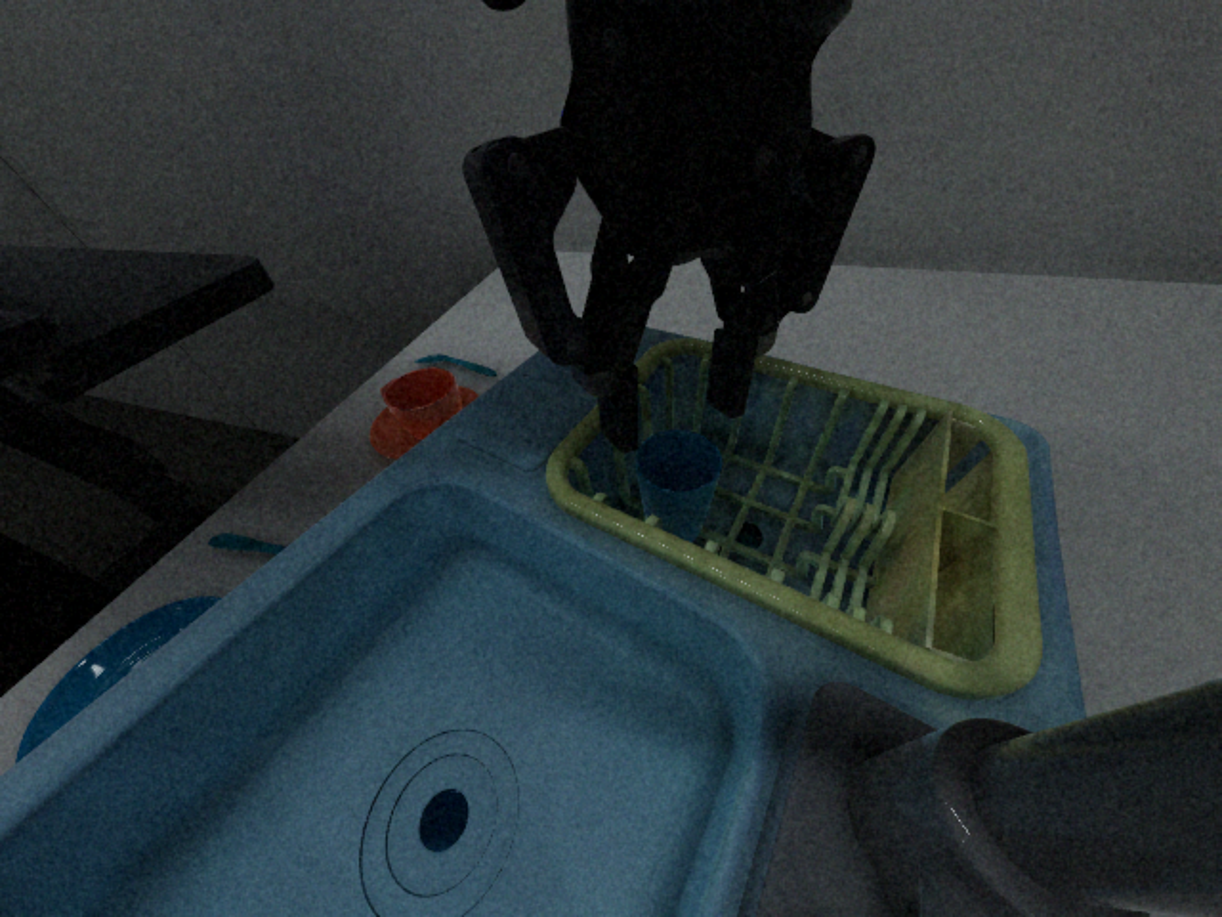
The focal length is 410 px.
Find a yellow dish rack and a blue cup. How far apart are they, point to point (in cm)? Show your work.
Yellow dish rack: at (978, 635), depth ≈ 13.7 cm
Blue cup: at (676, 499), depth ≈ 18.2 cm
Offset in the image plane ≈ 10.3 cm
Depth offset = 18.2 - 13.7 = 4.5 cm
Straight-line distance = √(offset in the image plane² + depth offset²) = √(10.3² + 4.5²) = 11.2 cm
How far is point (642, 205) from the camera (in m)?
0.119
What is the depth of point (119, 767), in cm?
12.9
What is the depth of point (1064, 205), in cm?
45.4
